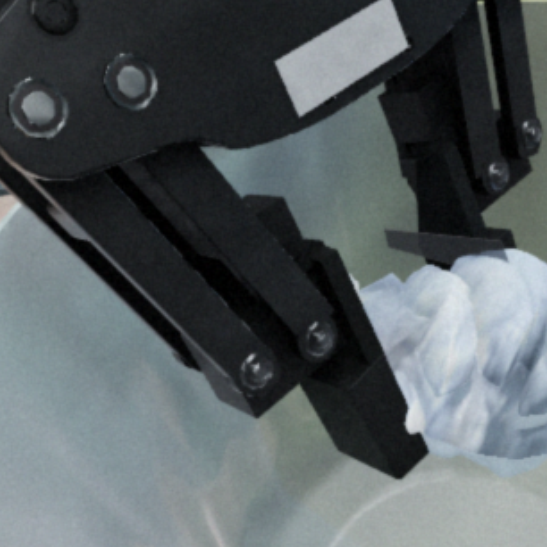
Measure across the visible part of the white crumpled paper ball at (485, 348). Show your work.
True span ≈ 3.5 cm
Endpoints: (454, 264), (530, 469)
Span in the image = sqrt((530 - 454)^2 + (469 - 264)^2) = 219 px
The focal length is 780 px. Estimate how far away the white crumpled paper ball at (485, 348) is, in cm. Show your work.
Depth = focal length * true span / span in the image = 780 * 3.5 / 219 = 12.5 cm
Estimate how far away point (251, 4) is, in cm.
9.0
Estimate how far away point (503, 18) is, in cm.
12.4
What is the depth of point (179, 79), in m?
0.086
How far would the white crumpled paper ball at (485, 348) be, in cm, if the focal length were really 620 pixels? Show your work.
Depth = focal length * true span / span in the image = 620 * 3.5 / 219 = 9.9 cm
